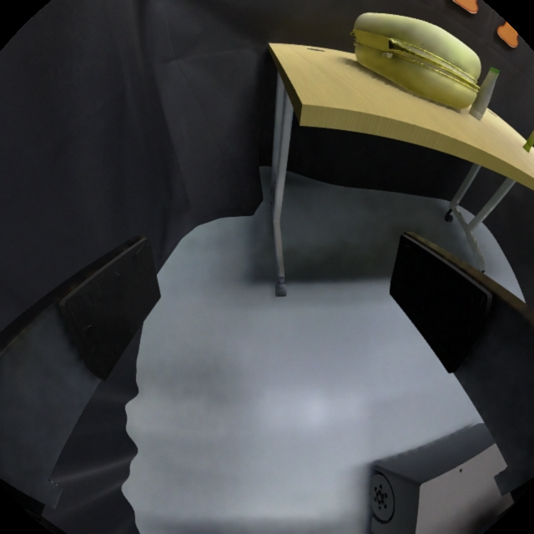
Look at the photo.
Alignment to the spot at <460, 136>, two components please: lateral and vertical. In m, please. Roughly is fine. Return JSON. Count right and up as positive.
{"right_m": 0.26, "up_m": 0.11}
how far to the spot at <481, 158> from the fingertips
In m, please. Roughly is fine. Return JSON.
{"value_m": 0.36}
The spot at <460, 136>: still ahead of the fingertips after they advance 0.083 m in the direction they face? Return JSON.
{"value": true}
